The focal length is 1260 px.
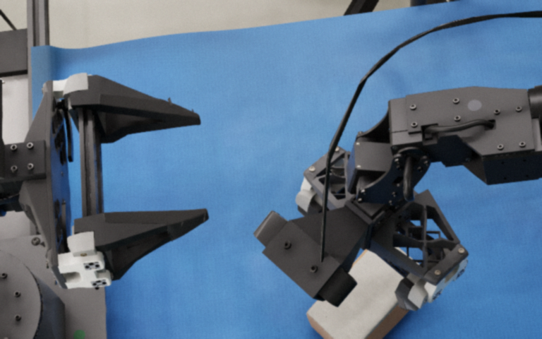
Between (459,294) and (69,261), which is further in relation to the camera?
(459,294)

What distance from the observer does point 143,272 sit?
4.044ft

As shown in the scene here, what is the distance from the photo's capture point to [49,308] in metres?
1.124

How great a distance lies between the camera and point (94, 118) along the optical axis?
917mm

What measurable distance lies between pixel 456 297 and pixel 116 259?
0.419 metres

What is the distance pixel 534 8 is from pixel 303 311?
1.337 ft

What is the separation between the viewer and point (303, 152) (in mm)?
1273

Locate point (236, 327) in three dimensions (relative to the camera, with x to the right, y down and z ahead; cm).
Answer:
(-3.3, 15.0, 120.0)

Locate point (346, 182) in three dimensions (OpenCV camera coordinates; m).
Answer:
(0.063, 0.011, 1.052)

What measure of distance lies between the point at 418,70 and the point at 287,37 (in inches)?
5.62

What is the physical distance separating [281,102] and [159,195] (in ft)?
0.523

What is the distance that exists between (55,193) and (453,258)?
13.17 inches

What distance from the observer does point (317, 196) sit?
1.074m

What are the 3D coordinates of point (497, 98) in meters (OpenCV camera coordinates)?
(0.167, -0.052, 0.928)

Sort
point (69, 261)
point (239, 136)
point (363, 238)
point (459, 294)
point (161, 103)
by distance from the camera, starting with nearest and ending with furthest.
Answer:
point (69, 261)
point (161, 103)
point (363, 238)
point (459, 294)
point (239, 136)

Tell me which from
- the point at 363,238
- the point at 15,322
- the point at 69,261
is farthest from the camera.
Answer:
the point at 15,322

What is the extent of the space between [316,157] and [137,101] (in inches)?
15.34

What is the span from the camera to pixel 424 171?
0.949m

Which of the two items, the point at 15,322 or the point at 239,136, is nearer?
the point at 15,322

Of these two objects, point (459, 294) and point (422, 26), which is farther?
point (422, 26)

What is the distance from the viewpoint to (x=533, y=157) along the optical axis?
90.1 centimetres

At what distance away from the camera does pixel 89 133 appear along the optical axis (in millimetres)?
898

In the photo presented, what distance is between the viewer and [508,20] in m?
1.317
